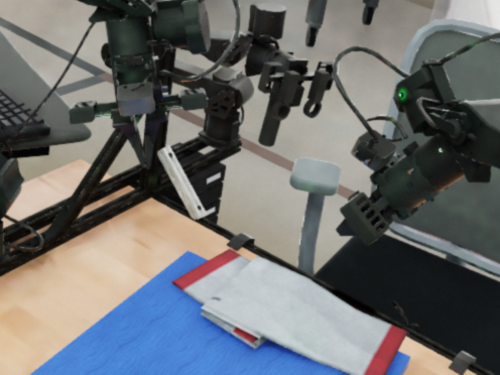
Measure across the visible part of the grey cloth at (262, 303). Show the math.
Real size ≈ 30.7 cm
Endpoints: (195, 268), (387, 369)
Size in pixels = √((387 − 195)² + (369 − 268)²) = 217 px
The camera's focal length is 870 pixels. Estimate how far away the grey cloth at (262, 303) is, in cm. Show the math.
Distance = focal length × real size ÷ size in pixels = 870 × 30.7 ÷ 217 = 123.1 cm
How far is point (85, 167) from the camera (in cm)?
163.7
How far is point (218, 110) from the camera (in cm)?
171.8
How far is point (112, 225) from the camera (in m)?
1.479
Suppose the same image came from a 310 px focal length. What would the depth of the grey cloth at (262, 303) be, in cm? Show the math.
Distance = focal length × real size ÷ size in pixels = 310 × 30.7 ÷ 217 = 43.9 cm
